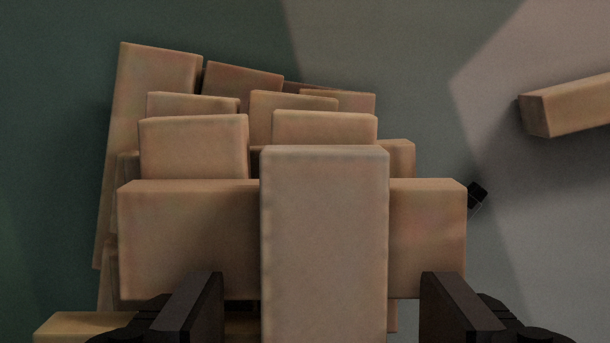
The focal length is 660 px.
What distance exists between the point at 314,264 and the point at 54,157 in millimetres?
152

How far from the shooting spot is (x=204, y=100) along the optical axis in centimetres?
18.2

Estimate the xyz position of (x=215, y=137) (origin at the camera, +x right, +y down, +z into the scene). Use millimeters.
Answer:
(-21, -8, 154)

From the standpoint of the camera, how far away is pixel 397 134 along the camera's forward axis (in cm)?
24.4

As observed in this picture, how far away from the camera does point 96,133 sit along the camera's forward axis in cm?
24.4

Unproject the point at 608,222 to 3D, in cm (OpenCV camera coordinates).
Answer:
(11.4, 1.9, 24.9)

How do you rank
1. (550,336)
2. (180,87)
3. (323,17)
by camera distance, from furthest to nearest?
(323,17) → (180,87) → (550,336)

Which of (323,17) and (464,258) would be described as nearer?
(464,258)

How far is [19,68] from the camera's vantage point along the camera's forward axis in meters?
0.240

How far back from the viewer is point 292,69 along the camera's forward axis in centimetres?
24.1

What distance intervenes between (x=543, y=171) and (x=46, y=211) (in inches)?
7.30

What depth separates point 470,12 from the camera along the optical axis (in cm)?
23.8

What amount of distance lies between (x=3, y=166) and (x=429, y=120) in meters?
0.158

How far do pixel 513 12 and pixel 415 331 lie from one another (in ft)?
0.407

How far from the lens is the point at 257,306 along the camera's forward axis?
6.87 inches

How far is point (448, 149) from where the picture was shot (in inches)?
9.64

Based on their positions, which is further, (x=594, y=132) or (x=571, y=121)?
(x=594, y=132)
